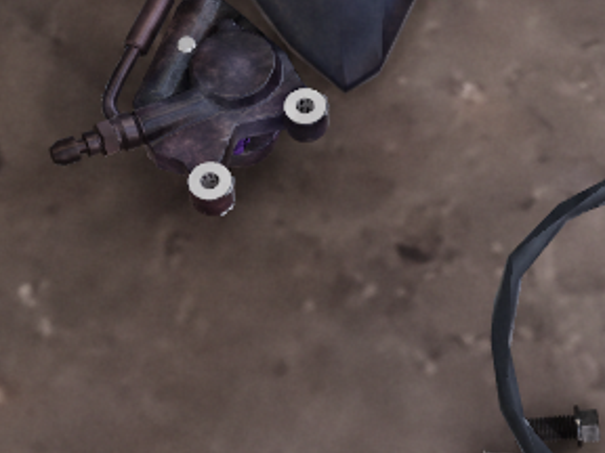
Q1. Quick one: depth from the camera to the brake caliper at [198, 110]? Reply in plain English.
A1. Judging by eye, the brake caliper at [198, 110] is 52.4 cm from the camera.

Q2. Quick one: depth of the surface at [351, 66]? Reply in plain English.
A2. Judging by eye, the surface at [351, 66] is 57.8 cm from the camera.

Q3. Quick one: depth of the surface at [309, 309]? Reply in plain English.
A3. Judging by eye, the surface at [309, 309] is 54.1 cm from the camera.

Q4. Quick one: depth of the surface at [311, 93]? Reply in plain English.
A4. Judging by eye, the surface at [311, 93] is 52.8 cm from the camera.

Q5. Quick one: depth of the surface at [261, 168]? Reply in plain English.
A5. Judging by eye, the surface at [261, 168] is 56.9 cm from the camera.

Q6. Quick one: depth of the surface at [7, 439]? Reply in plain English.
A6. Judging by eye, the surface at [7, 439] is 52.3 cm from the camera.

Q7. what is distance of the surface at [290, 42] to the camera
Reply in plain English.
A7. In this image, the depth of the surface at [290, 42] is roughly 58.9 cm.

